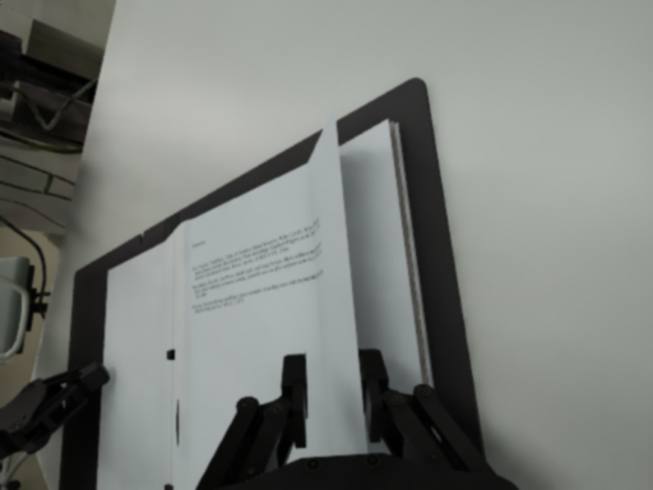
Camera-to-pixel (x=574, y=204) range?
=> 0.157 m
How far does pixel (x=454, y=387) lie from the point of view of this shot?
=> 0.177 m
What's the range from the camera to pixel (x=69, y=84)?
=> 0.617 m
